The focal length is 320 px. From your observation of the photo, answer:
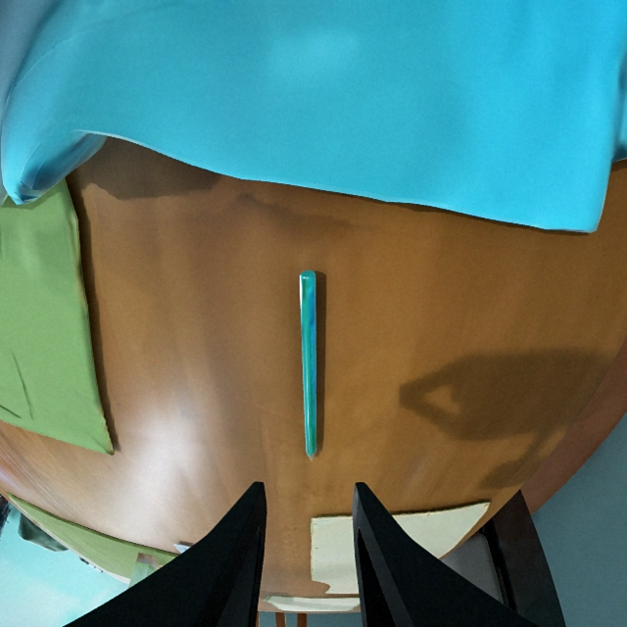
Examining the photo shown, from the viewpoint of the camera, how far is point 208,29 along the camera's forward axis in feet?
0.23

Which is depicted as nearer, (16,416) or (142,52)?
(142,52)

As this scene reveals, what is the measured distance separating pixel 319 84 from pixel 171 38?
0.05 metres

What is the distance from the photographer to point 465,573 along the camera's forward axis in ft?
1.26

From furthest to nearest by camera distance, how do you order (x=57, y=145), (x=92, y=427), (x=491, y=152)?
(x=92, y=427) → (x=491, y=152) → (x=57, y=145)

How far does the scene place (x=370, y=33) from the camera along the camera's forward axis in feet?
0.24

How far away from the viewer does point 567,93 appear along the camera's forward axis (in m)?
0.07

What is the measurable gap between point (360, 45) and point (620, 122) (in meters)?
0.12

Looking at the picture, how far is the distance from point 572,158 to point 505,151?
0.108 ft

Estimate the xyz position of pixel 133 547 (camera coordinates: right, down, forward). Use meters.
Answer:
(-0.284, 0.369, 0.361)

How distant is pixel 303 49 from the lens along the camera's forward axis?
0.07 metres

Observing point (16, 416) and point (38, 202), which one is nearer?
point (38, 202)

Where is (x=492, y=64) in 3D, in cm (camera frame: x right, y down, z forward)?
(6.0, -8.4, 7.4)

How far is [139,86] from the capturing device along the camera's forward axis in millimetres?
69

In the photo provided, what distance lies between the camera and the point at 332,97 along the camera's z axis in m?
0.08

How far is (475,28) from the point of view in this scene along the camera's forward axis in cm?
6.9

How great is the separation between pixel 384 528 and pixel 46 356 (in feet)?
0.67

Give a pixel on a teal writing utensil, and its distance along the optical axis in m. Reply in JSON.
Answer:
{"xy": [312, 345], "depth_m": 0.144}
